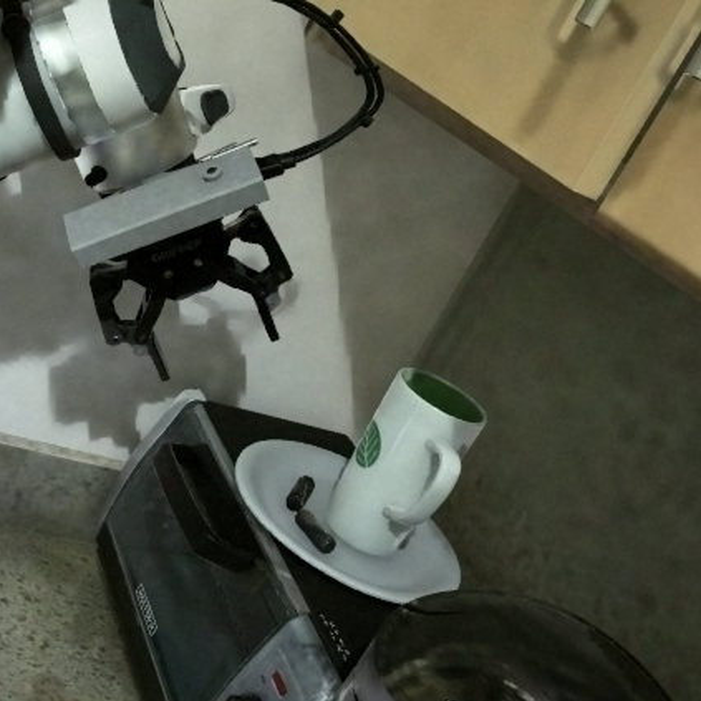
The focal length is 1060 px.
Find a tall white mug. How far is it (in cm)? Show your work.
Pixel: (438, 428)
Opposite edges: (358, 550), (450, 384)
Span in the image = √((450 − 358)² + (550 − 384)²) = 190 px
Physical span ≈ 16.5 cm
Distance = focal length × physical span ÷ span in the image = 1060 × 16.5 ÷ 190 = 92.1 cm
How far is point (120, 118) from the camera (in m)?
0.623
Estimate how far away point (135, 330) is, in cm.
81.7
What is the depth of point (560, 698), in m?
0.629
